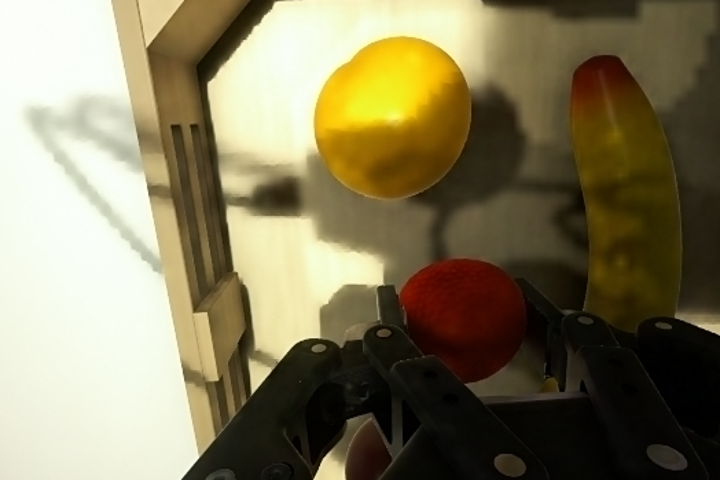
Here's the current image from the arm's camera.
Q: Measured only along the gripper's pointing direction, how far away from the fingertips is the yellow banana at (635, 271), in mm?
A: Close to 12 millimeters.
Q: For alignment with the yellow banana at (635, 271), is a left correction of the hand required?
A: no
